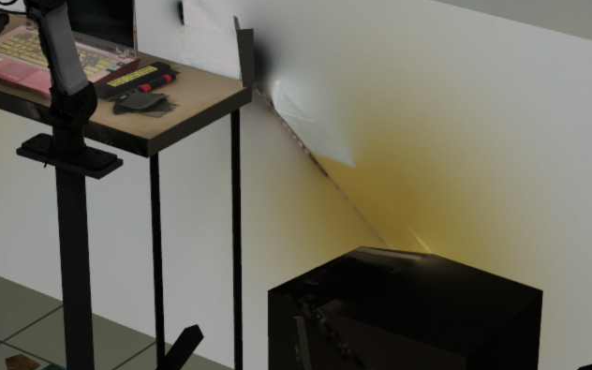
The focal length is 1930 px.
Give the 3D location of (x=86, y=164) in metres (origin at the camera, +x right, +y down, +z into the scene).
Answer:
(-0.415, -0.041, 3.823)

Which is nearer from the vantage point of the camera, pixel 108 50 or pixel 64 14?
pixel 64 14

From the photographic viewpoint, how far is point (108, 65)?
426.4 centimetres

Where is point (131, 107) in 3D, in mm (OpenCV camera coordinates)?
(-349, -165, 4095)

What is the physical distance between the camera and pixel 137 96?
13.562 ft

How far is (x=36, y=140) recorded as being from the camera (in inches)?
154.27

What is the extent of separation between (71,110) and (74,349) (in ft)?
1.833

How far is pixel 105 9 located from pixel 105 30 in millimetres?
48

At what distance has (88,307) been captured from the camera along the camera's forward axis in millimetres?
4043

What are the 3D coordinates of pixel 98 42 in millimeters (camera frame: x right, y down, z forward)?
(-444, -321, 4348)

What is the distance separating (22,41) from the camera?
14.389 ft

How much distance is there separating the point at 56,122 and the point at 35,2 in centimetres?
26.3

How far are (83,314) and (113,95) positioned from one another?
486mm

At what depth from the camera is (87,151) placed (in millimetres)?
3876

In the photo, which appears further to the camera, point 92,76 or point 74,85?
point 92,76

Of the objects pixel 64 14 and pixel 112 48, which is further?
pixel 112 48

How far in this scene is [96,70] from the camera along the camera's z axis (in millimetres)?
4241

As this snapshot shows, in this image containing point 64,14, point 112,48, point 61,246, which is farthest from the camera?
point 112,48

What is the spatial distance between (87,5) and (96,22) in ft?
0.143

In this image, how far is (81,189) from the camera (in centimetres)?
391.7

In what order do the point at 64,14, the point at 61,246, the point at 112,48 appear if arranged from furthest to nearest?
the point at 112,48 > the point at 61,246 > the point at 64,14

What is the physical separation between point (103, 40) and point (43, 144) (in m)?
0.504

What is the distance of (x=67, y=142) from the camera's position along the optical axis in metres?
3.840
